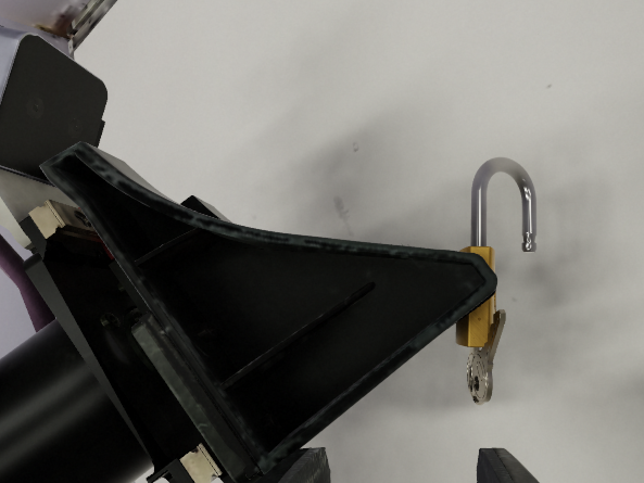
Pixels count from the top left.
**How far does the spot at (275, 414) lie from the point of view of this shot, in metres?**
0.144 metres

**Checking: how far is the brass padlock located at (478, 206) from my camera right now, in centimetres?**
15.2 centimetres

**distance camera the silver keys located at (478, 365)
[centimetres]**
14.6 centimetres

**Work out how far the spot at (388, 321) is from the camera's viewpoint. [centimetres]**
14.4 centimetres

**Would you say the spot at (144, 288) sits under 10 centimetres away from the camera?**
no

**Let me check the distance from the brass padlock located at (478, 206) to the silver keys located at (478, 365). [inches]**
2.0 inches

